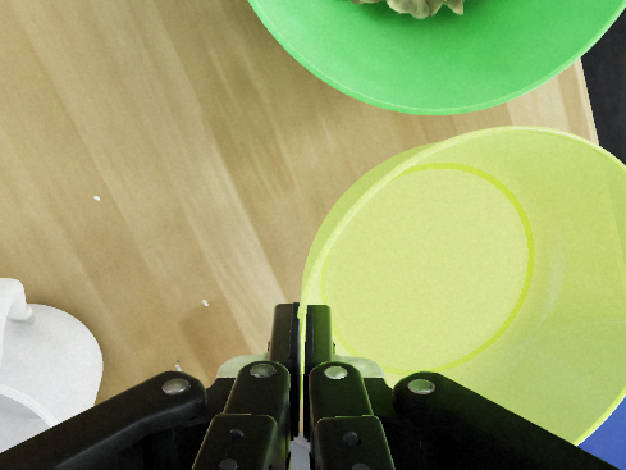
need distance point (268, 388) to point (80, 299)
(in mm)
199
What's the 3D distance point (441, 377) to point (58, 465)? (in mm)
78
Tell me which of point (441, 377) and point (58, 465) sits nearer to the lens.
point (58, 465)
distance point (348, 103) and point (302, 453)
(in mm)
177
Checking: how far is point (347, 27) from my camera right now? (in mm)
265
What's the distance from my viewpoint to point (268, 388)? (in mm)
131
